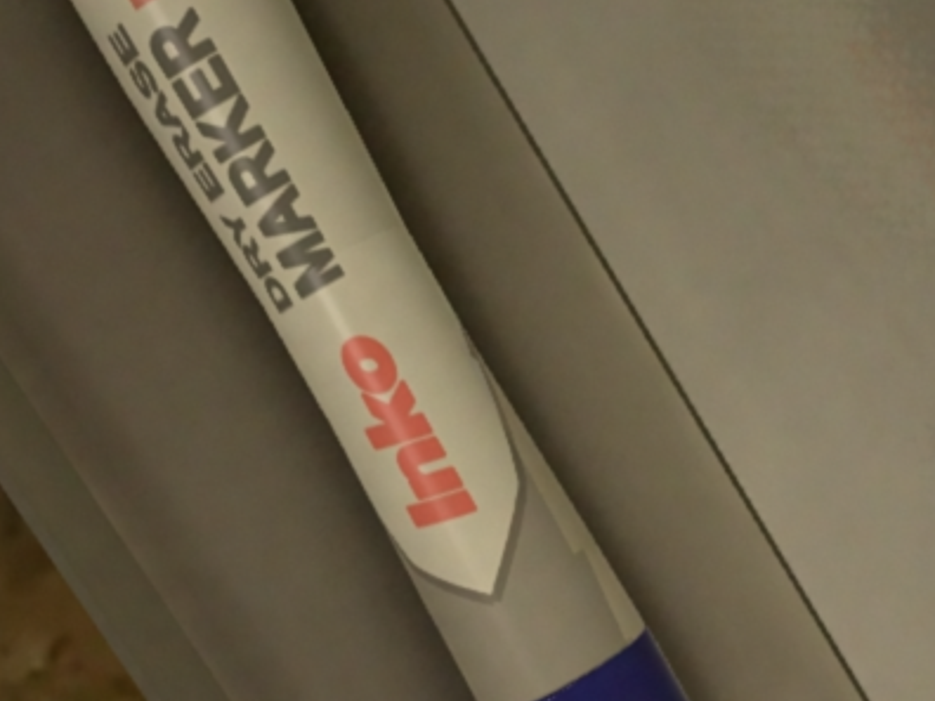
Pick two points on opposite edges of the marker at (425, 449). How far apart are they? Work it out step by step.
Real span ≈ 1.5 cm
Edges: (362, 486), (509, 401)
Span in the image = √((509 - 362)² + (486 - 401)²) = 170 px
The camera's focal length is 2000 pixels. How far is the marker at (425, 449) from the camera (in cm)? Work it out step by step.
Distance from the camera = focal length · real span / span in the image = 2000 · 1.5 / 170 = 17.6 cm
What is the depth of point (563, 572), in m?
0.178
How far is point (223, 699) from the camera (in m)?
0.185
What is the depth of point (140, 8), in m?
0.167
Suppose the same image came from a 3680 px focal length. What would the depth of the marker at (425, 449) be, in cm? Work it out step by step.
Distance from the camera = focal length · real span / span in the image = 3680 · 1.5 / 170 = 32.5 cm
